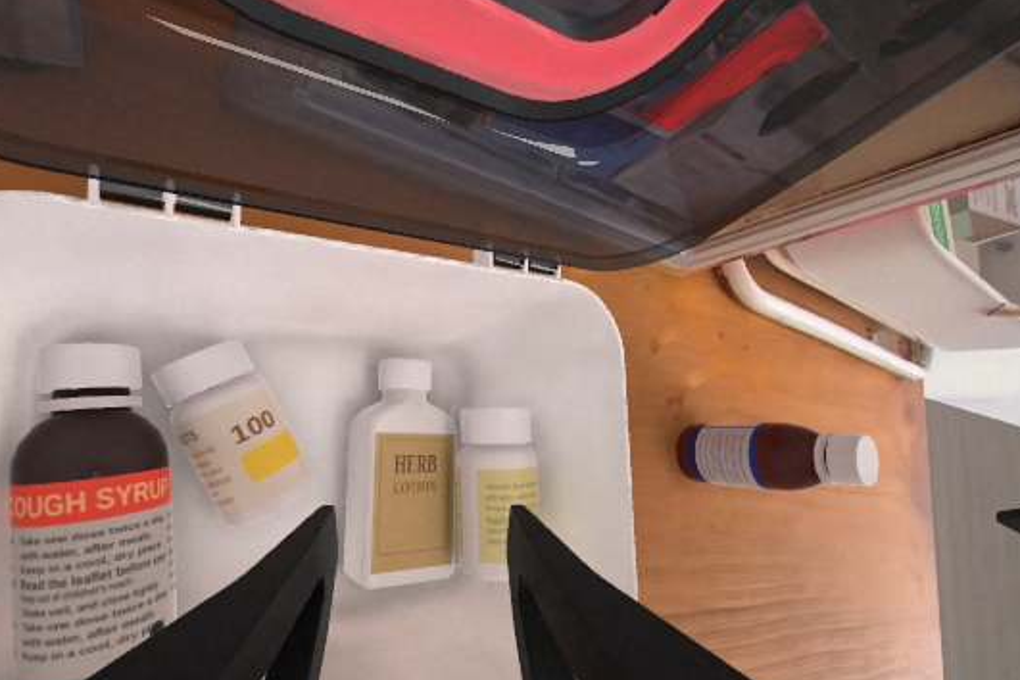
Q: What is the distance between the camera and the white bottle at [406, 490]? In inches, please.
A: 9.0 inches
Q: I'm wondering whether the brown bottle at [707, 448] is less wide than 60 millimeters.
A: Yep
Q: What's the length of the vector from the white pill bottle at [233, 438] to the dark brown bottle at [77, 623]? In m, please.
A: 0.071 meters
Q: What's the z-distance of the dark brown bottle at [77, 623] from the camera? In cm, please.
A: 15.3 centimeters
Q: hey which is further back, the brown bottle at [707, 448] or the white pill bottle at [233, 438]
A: The brown bottle
